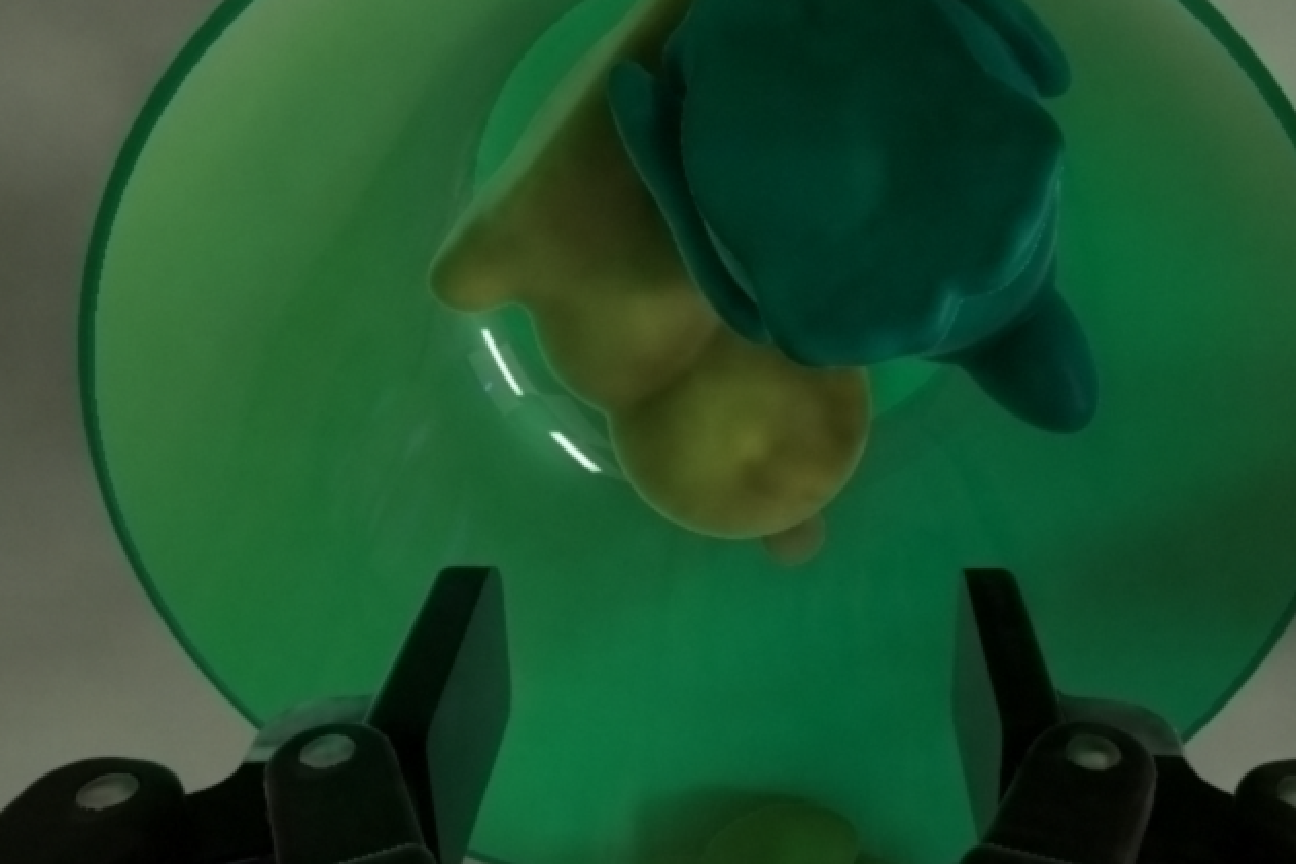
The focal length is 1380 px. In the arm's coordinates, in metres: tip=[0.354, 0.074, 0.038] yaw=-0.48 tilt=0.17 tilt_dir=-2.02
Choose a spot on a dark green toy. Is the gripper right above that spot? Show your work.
Dark green toy: pixel (774, 180)
Going straight down, the gripper lands at: (735, 439)
Offset right in the picture ≈ 0.007 m
Offset up in the picture ≈ 0.052 m
Picture right, in the arm's axes = (cos(yaw), sin(yaw)) = (cos(-0.48), sin(-0.48)) = (0.887, -0.462)
Picture up, in the arm's axes = (-sin(yaw), cos(yaw)) = (0.462, 0.887)
Move = offset right · picture right + offset up · picture up = 0.007 · (0.887, -0.462) + 0.052 · (0.462, 0.887) = (0.030, 0.043) m
New position = tip + move = (0.354, 0.074) + (0.030, 0.043) = (0.384, 0.117) m
Distance to move = √(0.030² + 0.043²) = 0.052 m
Lined up (within 0.02 m)? 0.052 ≥ 0.02, so no
